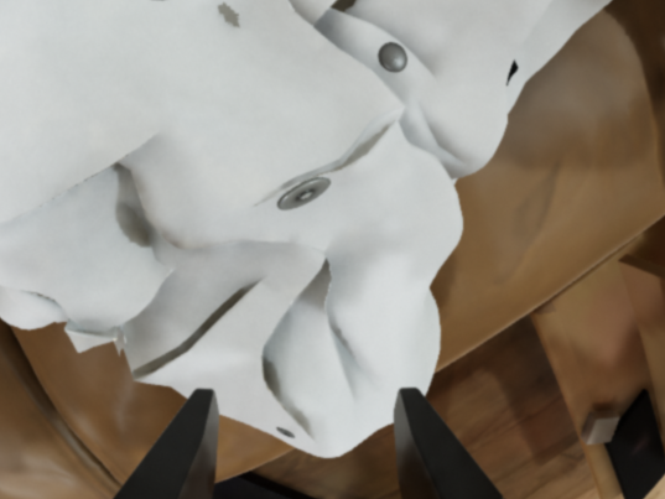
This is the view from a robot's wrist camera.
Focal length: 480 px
range offset the spot at 559,424 behind the dark flat slab seen at 635,441: 14.0 cm
closer one (the spot at 609,289, the spot at 204,62): the spot at 204,62
which farther the spot at 649,457 vs the spot at 653,497: the spot at 653,497
closest between the spot at 450,336 and the spot at 409,284: the spot at 409,284
